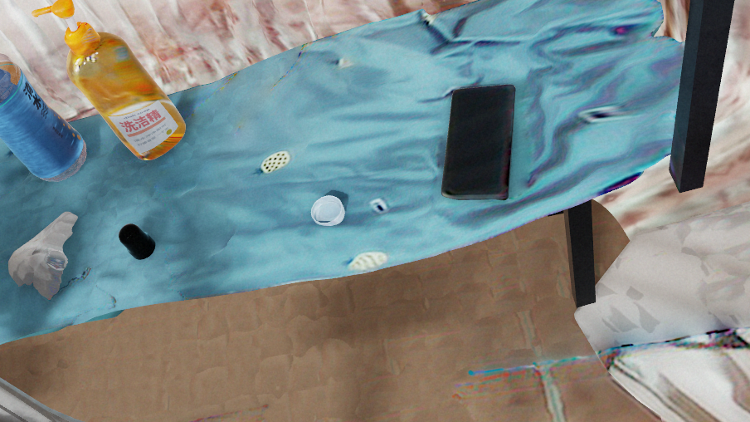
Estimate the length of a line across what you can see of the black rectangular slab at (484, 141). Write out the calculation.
True size: about 7.8 cm
Edges: (447, 139), (512, 143)
Apparent size = sqrt((512 - 447)^2 + (143 - 139)^2) = 65 px
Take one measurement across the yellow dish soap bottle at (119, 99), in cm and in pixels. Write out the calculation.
True size: about 8.2 cm
Edges: (100, 114), (150, 75)
Apparent size = sqrt((150 - 100)^2 + (114 - 75)^2) = 63 px
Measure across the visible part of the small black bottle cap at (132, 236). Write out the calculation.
True size: about 5.2 cm
Edges: (122, 226), (150, 254)
Apparent size = sqrt((150 - 122)^2 + (254 - 226)^2) = 40 px
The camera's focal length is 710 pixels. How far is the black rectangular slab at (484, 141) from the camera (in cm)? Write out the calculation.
Depth = focal length * true size / apparent size = 710 * 7.8 / 65 = 85.2 cm
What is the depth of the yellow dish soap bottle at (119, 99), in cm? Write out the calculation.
Depth = focal length * true size / apparent size = 710 * 8.2 / 63 = 92.4 cm
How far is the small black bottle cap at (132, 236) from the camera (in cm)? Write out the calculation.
Depth = focal length * true size / apparent size = 710 * 5.2 / 40 = 92.3 cm
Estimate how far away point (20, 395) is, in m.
0.550
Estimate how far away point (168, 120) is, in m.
0.973
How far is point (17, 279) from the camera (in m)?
0.914
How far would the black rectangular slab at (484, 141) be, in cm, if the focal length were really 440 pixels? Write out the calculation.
Depth = focal length * true size / apparent size = 440 * 7.8 / 65 = 52.8 cm
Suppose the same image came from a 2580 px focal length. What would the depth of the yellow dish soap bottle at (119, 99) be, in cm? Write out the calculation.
Depth = focal length * true size / apparent size = 2580 * 8.2 / 63 = 335.8 cm
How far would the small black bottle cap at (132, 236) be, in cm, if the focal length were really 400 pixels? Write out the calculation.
Depth = focal length * true size / apparent size = 400 * 5.2 / 40 = 52.0 cm
